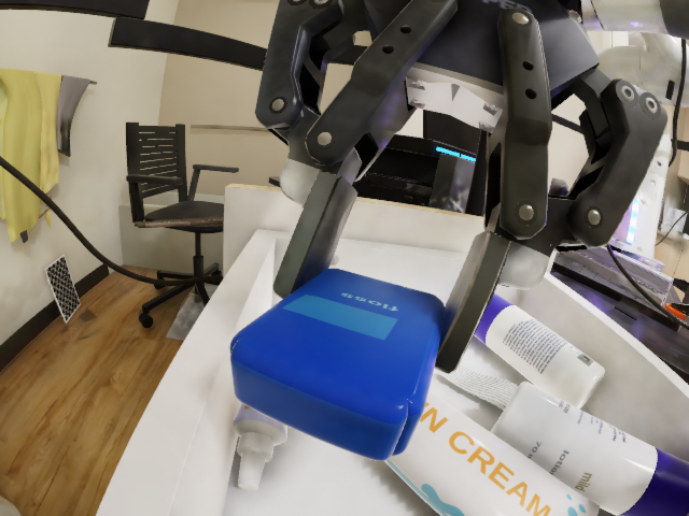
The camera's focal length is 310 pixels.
1. I'd like the distance from the camera to the white cylindrical container @ (542, 350). (Unit: m) Format: JSON
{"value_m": 0.161}
2. depth of the black patterned panel @ (55, 278)
(Unit: m) Format: JSON
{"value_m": 1.010}
3. I want the one farther from the camera, the spot at (234, 203) or the office chair @ (136, 147). Format: JSON
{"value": "office chair @ (136, 147)"}
4. How far does the camera sit from the spot at (514, 131) in m? Format: JSON
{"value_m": 0.064}
